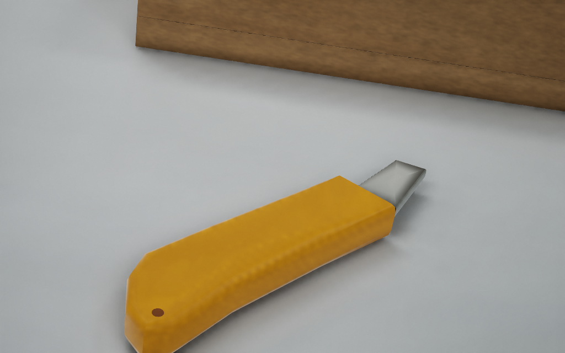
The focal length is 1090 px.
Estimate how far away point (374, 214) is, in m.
0.404
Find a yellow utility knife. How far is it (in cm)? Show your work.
Location: (209, 260)
Edge pixels: (252, 210), (291, 281)
Span in the image = sqrt((291 - 252)^2 + (281 - 210)^2) = 81 px
Real span ≈ 3.0 cm
Depth = focal length * real span / span in the image = 1090 * 3.0 / 81 = 40.4 cm
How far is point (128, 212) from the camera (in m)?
0.412
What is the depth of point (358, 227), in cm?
39.9
